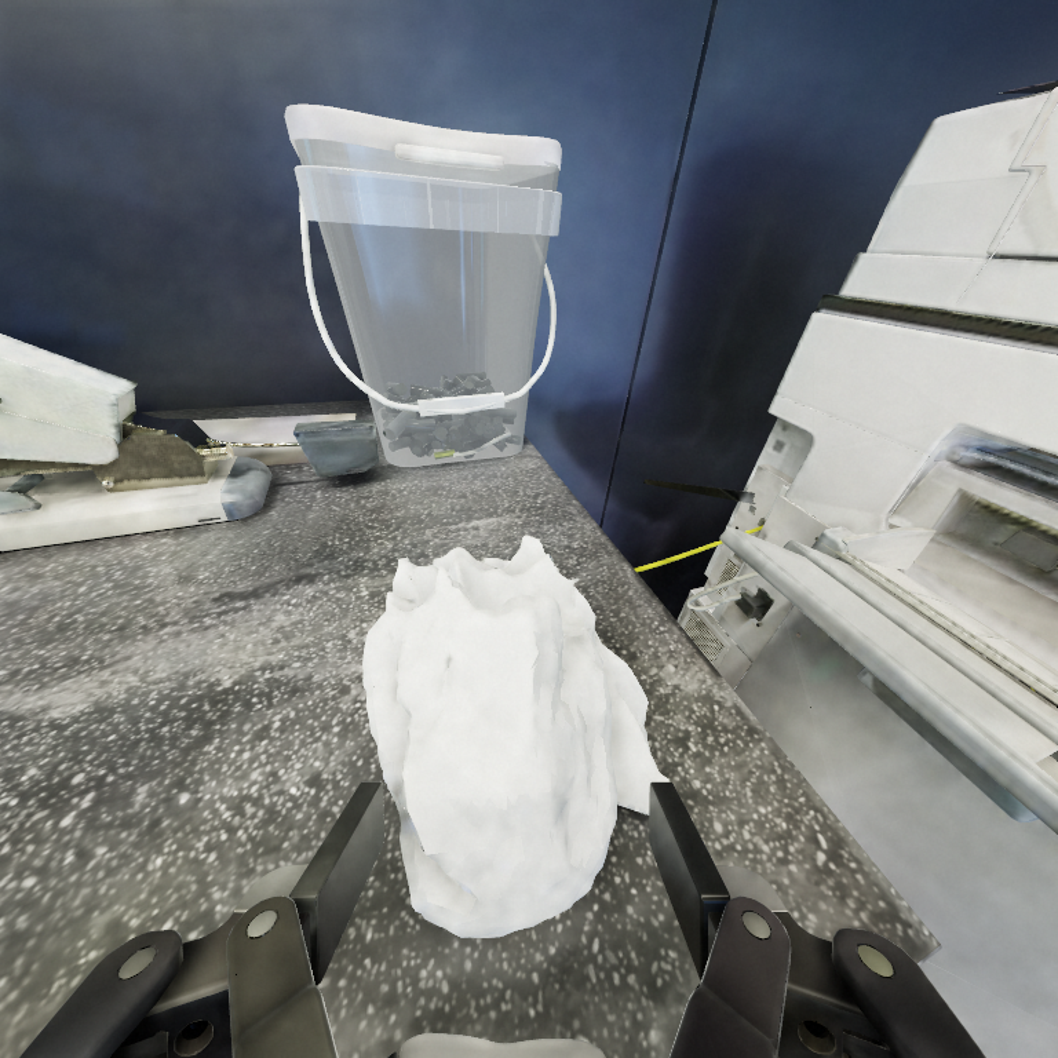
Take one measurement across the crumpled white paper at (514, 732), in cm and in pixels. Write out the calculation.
Physical span ≈ 12.2 cm
Edge pixels: (380, 764), (647, 701)
Span in pixels = sqrt((647 - 380)^2 + (764 - 701)^2) = 274 px
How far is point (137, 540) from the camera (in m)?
0.282
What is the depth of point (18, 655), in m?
0.205
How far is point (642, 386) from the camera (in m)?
0.684
